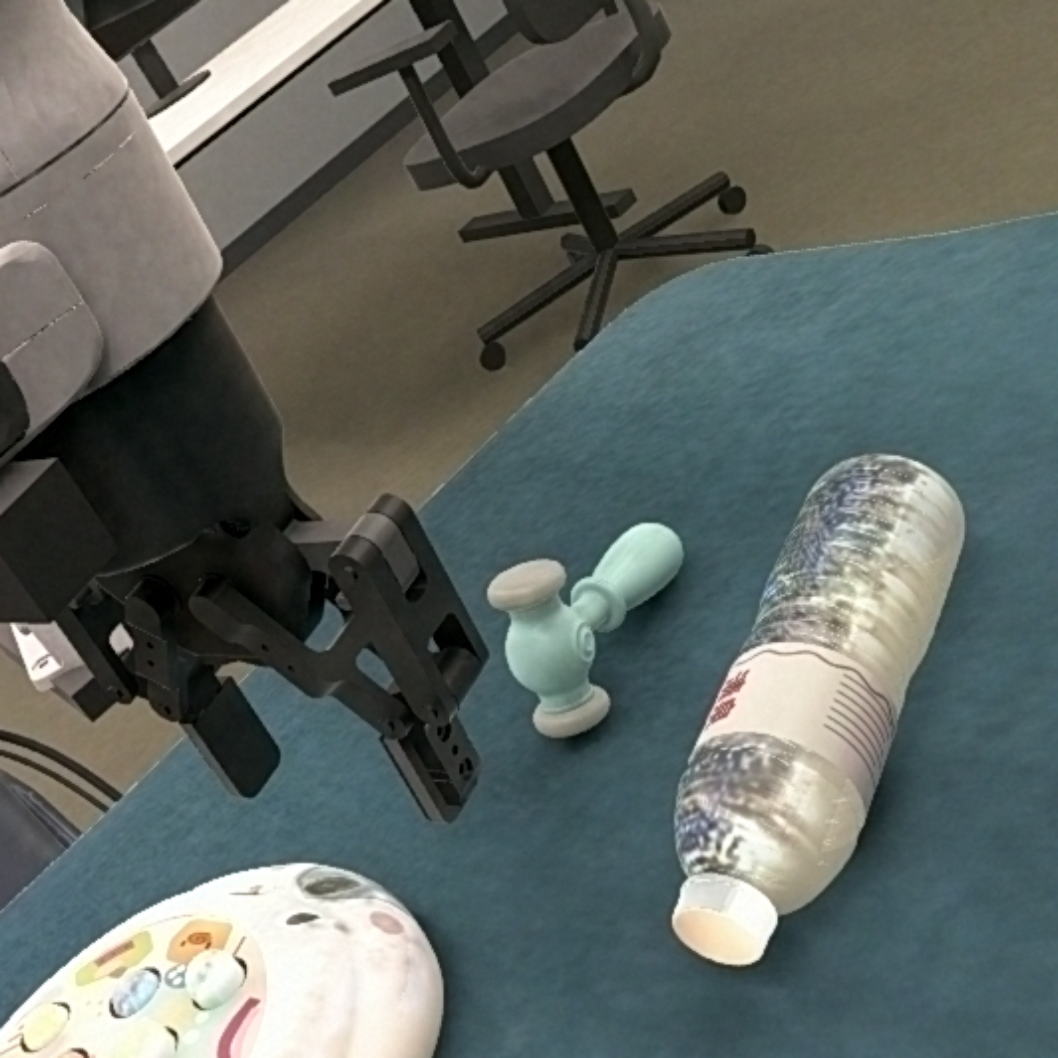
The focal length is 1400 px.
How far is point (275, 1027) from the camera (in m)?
0.492
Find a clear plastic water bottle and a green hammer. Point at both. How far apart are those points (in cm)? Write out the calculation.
Clear plastic water bottle: at (891, 524), depth ~ 52.0 cm
Green hammer: at (631, 569), depth ~ 63.6 cm
Difference in the image plane ~ 7.7 cm
Depth difference = 63.6 - 52.0 = 11.6 cm
Distance = sqrt(difference in the image plane**2 + depth difference**2) = sqrt(7.7**2 + 11.6**2) = 13.9 cm
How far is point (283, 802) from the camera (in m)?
0.700
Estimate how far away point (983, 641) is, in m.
0.528
